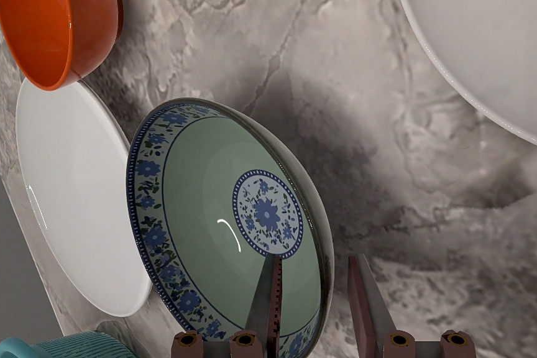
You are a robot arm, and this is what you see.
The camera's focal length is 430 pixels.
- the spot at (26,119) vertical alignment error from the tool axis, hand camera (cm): up: 2.4
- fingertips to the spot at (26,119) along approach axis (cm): 23.7
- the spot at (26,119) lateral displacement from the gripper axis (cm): left: 27.1
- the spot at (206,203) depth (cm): 28.6
